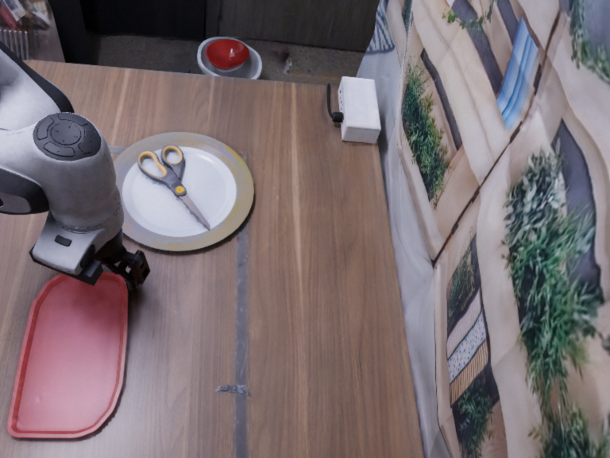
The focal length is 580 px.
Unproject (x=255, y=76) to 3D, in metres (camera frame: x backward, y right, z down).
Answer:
(-2.206, -0.189, -0.579)

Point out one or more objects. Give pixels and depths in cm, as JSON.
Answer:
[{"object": "white power outlet box", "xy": [365, 124], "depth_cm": 113.5}, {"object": "scissors", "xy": [173, 185], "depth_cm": 102.6}, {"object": "pink tray", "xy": [55, 359], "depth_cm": 84.5}]

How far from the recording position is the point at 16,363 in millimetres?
837

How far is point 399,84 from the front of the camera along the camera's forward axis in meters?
1.142

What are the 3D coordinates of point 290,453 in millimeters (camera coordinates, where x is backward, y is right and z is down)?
(-825, -21, 319)

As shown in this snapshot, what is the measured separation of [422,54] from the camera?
36.16 inches

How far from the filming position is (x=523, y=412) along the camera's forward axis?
52.4cm

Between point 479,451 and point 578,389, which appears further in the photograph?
point 479,451

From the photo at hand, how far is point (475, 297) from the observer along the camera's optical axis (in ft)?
2.213

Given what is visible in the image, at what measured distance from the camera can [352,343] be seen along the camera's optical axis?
93.1 cm

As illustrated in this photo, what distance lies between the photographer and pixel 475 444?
62.3cm

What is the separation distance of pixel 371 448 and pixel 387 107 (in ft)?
2.312

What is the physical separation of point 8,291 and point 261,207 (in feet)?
1.424

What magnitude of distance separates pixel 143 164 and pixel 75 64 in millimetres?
300

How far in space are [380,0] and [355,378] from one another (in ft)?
2.778

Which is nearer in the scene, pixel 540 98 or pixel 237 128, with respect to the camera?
pixel 540 98

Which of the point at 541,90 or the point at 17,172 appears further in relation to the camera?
the point at 17,172

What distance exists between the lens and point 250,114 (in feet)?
3.837
